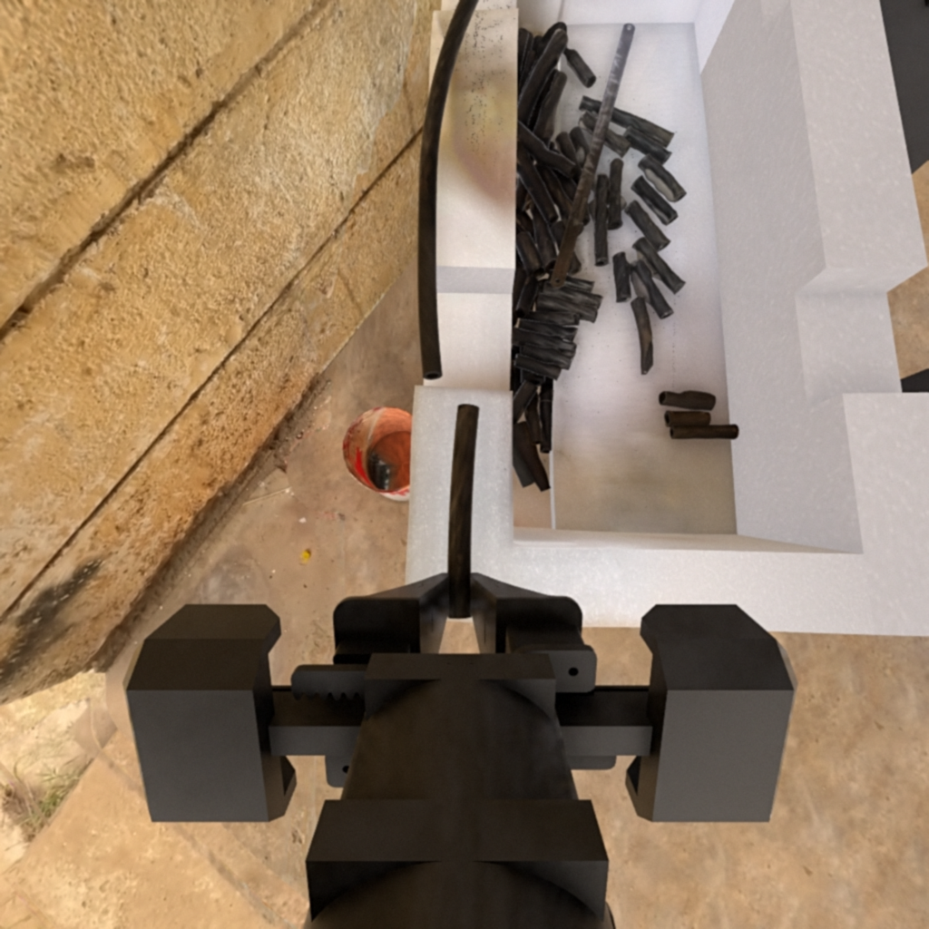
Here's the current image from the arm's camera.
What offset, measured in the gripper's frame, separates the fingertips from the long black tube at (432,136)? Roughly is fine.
2 cm left, 24 cm up, 11 cm forward.
